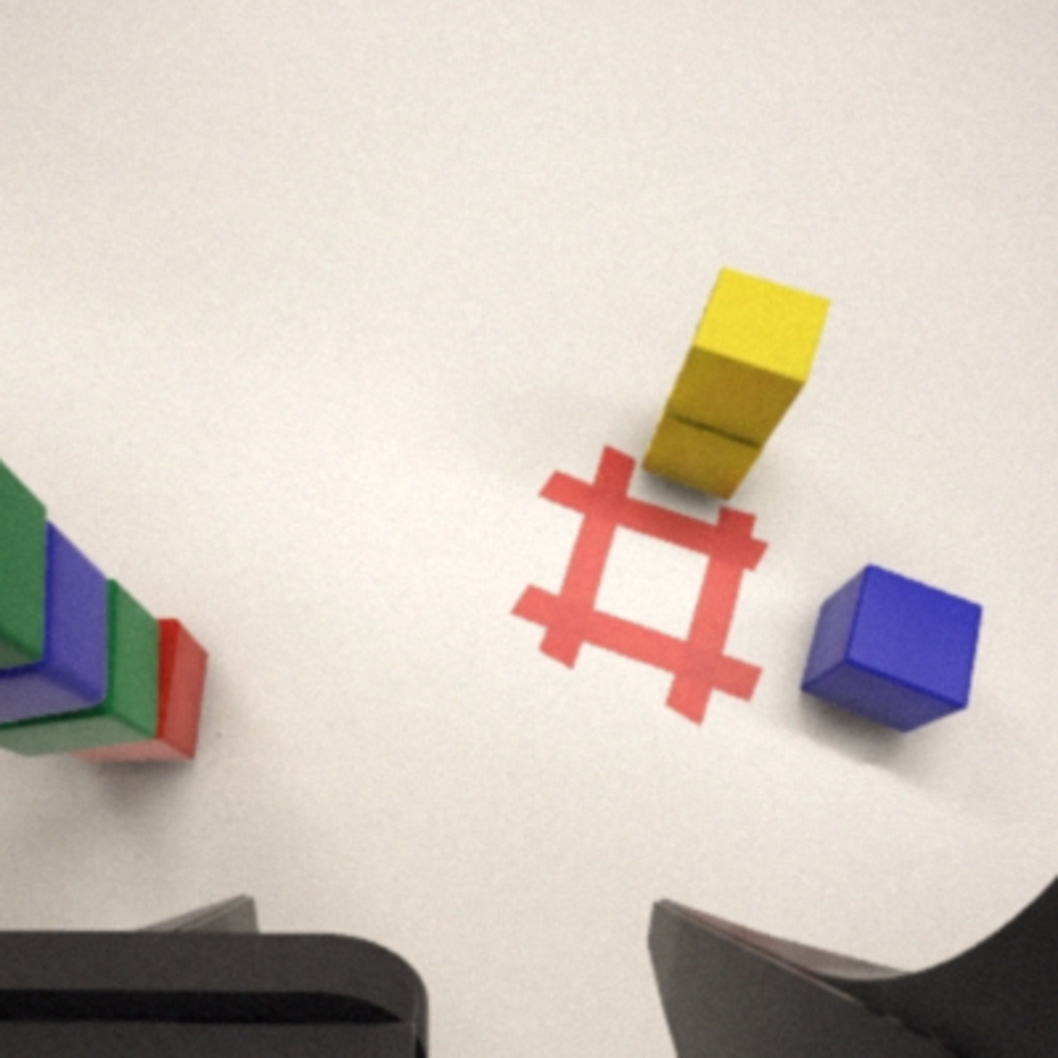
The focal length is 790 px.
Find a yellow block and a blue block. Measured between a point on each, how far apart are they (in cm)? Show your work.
Yellow block: pixel (763, 326), depth ≈ 33.8 cm
Blue block: pixel (911, 636), depth ≈ 33.2 cm
Difference across the image ≈ 14.5 cm
Depth difference = 33.8 − 33.2 = 0.6 cm
Straight-line distance = √(difference across the image² + depth difference²) = √(14.5² + 0.6²) = 14.5 cm
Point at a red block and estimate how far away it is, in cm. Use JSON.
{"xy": [183, 736], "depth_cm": 33.6}
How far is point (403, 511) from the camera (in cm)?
40.9
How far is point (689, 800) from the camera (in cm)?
34.9
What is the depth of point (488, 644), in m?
0.379
